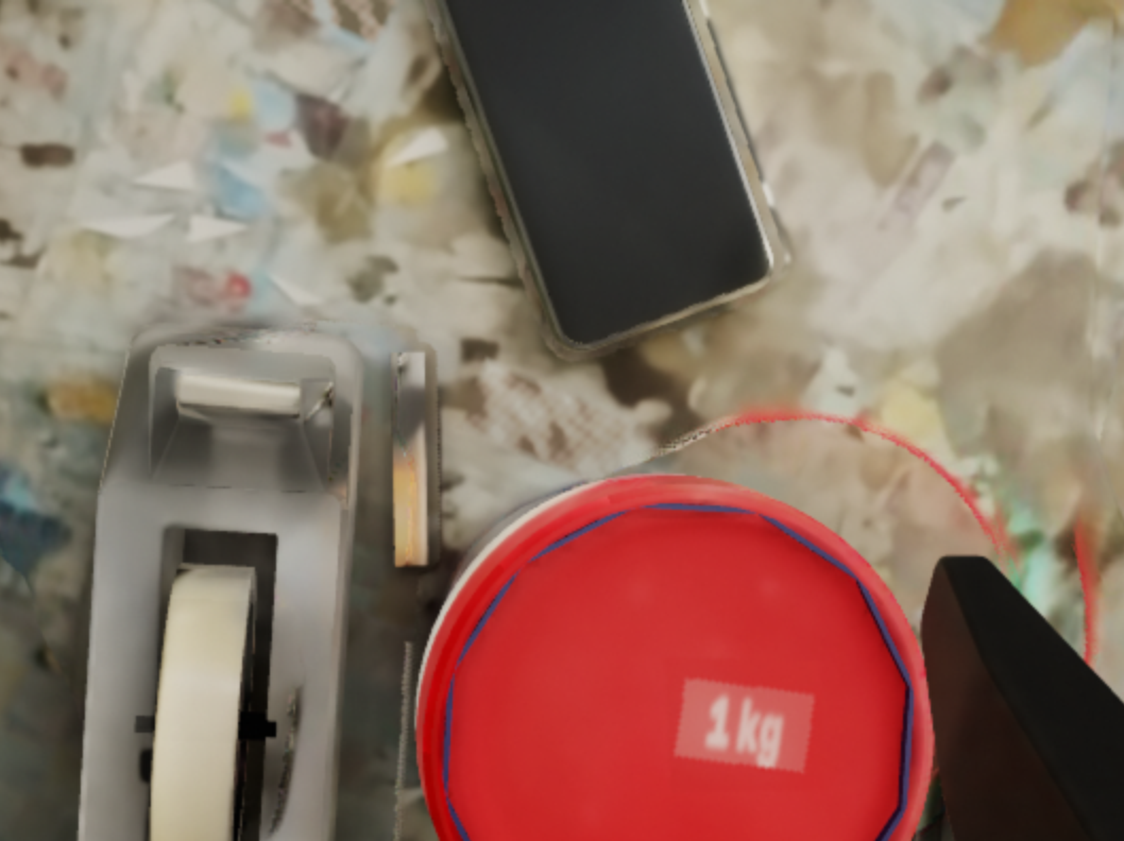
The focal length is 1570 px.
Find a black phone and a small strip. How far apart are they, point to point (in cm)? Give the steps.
Black phone: at (640, 134), depth ≈ 49.9 cm
Small strip: at (411, 506), depth ≈ 49.6 cm
Offset across the image ≈ 13.8 cm
Depth offset = 49.9 − 49.6 = 0.3 cm
Distance = √(offset across the image² + depth offset²) = √(13.8² + 0.3²) = 13.8 cm
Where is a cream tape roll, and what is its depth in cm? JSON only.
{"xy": [192, 754], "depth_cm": 38.8}
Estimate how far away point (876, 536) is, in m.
0.52
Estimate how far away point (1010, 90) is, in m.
0.52
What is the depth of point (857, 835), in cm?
40.3
